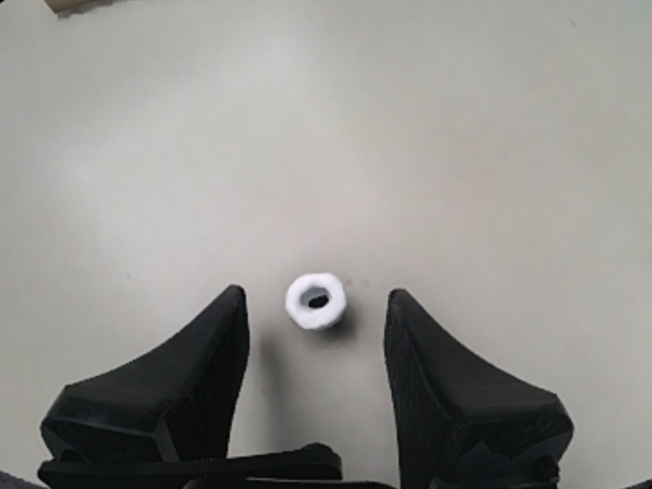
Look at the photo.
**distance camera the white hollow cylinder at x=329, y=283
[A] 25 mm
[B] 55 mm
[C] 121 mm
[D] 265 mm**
C

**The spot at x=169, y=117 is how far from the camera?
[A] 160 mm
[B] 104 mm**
A

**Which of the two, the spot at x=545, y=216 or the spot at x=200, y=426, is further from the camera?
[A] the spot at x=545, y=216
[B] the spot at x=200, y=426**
A

